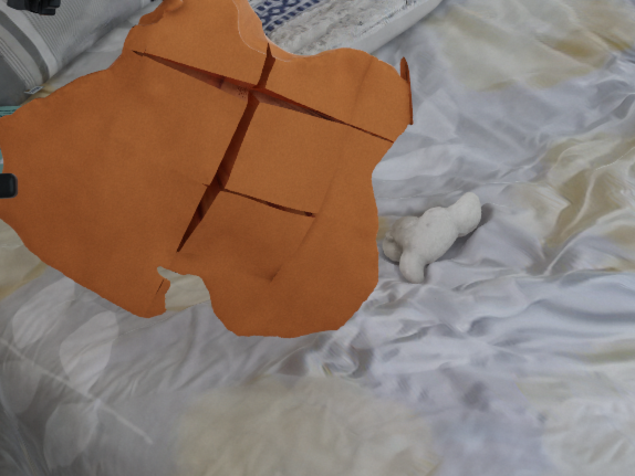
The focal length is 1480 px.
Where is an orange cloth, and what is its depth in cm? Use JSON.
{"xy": [237, 187], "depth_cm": 192.0}
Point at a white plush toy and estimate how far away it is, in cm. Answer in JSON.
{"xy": [429, 235], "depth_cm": 231.2}
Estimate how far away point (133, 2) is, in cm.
329.0
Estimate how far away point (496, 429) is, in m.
1.964
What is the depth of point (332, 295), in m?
2.046
